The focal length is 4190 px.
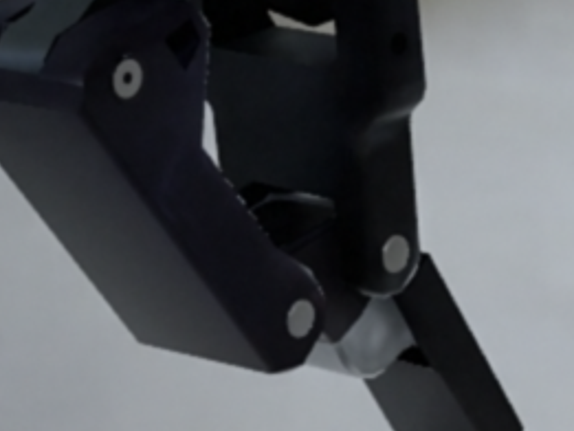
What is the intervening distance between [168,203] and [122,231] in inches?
0.46

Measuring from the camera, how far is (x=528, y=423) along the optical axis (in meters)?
0.698

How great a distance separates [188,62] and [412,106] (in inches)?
1.62

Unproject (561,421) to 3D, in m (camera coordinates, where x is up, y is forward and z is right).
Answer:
(-0.034, 0.699, 0.046)

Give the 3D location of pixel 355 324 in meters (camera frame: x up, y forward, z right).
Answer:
(-0.015, 0.566, 0.009)

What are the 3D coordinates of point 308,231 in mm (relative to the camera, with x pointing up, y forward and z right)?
(-2, 558, 3)

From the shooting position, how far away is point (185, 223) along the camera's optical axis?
20.91 inches

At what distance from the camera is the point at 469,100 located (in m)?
0.782

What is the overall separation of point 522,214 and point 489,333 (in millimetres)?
37

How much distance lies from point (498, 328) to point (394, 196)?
0.540 feet

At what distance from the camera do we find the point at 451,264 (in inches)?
29.03

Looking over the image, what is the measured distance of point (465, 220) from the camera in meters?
0.749

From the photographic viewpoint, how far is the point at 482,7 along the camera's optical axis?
0.810 m

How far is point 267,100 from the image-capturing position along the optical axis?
0.561 metres

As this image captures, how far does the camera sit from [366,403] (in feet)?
2.309

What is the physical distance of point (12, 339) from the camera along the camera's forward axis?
72.1cm
